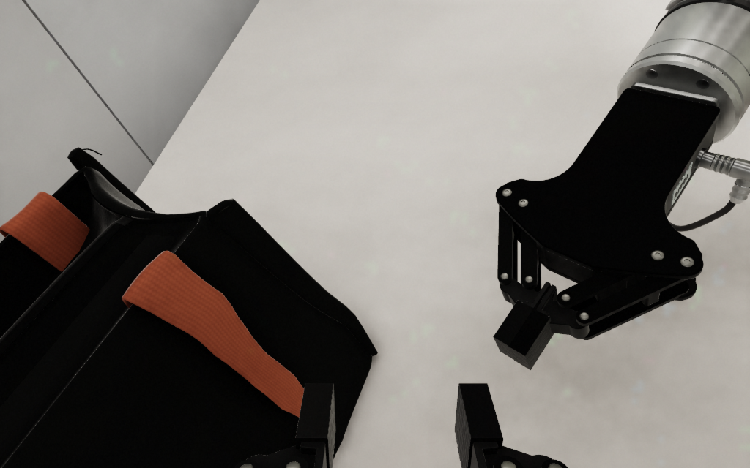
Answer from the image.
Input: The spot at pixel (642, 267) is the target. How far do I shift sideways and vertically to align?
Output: right by 0.100 m, up by 0.008 m
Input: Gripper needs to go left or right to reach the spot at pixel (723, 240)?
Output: right
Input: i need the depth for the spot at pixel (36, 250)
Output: 0.268 m
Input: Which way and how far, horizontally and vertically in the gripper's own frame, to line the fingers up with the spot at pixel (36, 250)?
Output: left by 0.184 m, down by 0.016 m
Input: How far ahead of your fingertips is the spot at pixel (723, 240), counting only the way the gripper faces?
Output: 0.215 m
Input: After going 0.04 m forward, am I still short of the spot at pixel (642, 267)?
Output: yes
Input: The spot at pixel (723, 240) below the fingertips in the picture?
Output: no
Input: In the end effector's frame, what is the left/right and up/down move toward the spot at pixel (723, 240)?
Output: right by 0.240 m, down by 0.052 m
